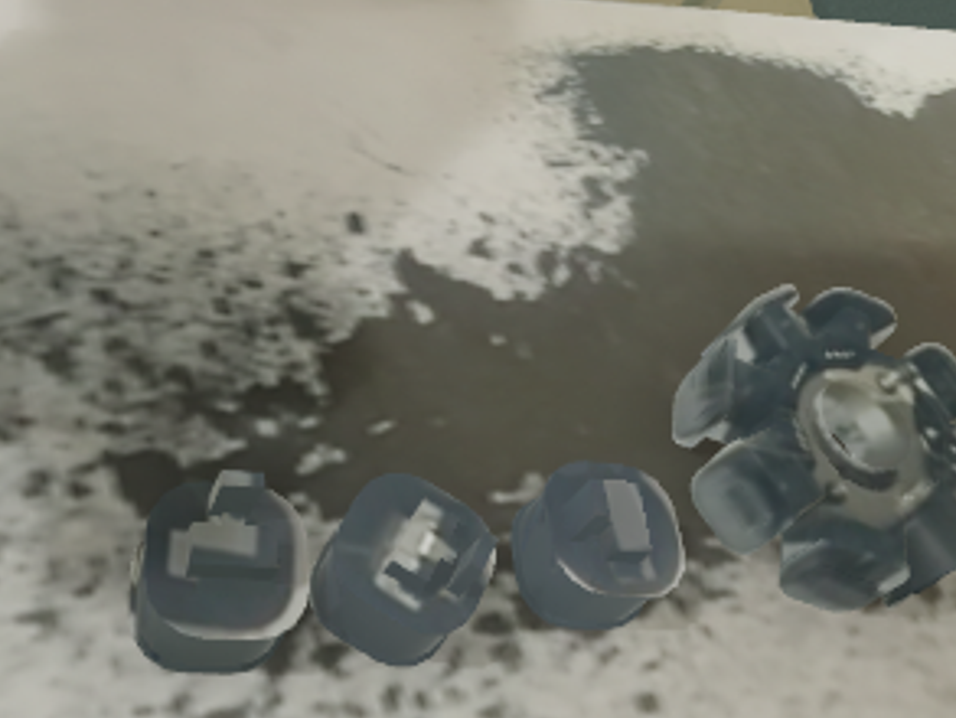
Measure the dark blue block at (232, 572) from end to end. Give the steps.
Physical size ≈ 3.6 cm
Opposite edges: (130, 572), (309, 572)
Apparent size = 309 - 130 = 179 px
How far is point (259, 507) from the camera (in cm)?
24.5
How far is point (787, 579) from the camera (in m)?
0.295
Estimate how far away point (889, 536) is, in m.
0.286
